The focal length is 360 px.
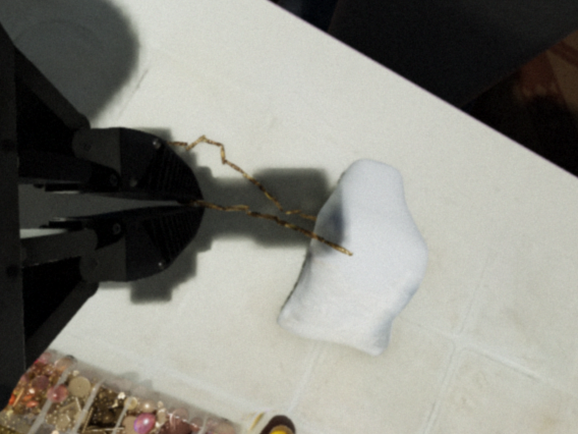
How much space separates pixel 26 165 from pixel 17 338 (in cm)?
4.1

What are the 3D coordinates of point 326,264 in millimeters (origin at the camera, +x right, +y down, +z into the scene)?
(20, 24, 186)

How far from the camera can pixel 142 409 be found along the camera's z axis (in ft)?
0.710

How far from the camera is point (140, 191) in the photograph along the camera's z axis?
134 mm

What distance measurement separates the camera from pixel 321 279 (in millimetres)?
192

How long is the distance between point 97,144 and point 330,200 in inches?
4.76

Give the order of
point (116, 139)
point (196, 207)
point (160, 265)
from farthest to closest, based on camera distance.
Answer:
point (196, 207) → point (160, 265) → point (116, 139)

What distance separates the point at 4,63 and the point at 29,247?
0.137 feet

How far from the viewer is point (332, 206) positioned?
0.628ft

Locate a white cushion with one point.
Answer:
[335,308]

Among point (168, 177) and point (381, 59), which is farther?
point (381, 59)

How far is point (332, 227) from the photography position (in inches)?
7.20

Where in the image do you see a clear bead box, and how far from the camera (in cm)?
(174,408), 21.8 cm

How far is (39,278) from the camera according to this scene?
0.110 metres

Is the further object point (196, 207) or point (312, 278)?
point (312, 278)

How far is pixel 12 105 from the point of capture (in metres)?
0.073

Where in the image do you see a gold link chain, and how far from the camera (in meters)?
[296, 228], 0.179 meters

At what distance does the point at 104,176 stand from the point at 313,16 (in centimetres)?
70.8

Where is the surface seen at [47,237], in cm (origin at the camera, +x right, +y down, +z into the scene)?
(-6.1, 0.5, 9.5)

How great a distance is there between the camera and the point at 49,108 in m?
0.100
